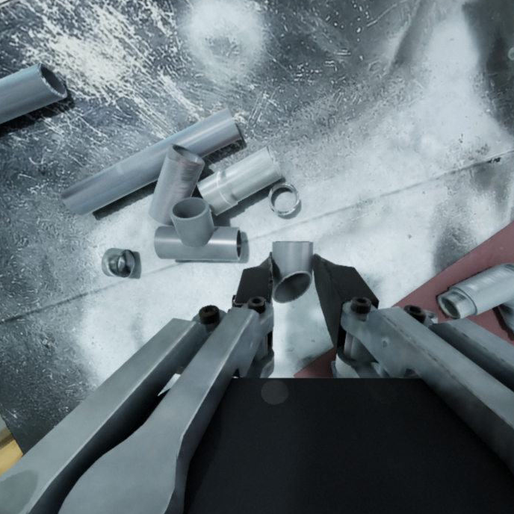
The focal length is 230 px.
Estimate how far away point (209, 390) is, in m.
0.04
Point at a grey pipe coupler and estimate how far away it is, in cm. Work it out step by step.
Location: (246, 170)
Endpoints: (204, 200), (277, 160)
Size in the image = sqrt((277 - 204)^2 + (200 - 160)^2) = 83 px
Real size: about 6.0 cm
Distance from the camera = focal length * real size / size in the image = 230 * 6.0 / 83 = 16.6 cm
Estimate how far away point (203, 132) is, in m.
0.17
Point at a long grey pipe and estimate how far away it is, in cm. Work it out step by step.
Location: (113, 183)
Endpoints: (67, 206), (234, 122)
Size in the image = sqrt((234 - 67)^2 + (206 - 122)^2) = 187 px
Real size: about 14.2 cm
Distance from the camera = focal length * real size / size in the image = 230 * 14.2 / 187 = 17.5 cm
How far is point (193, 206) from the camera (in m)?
0.17
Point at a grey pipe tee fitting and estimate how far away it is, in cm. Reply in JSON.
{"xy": [189, 223], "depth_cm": 15.2}
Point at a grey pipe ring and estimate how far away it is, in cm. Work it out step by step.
Location: (125, 263)
Endpoints: (116, 277), (119, 248)
Size in the image = sqrt((119 - 116)^2 + (277 - 248)^2) = 29 px
Real size: about 2.3 cm
Distance from the camera = focal length * real size / size in the image = 230 * 2.3 / 29 = 18.2 cm
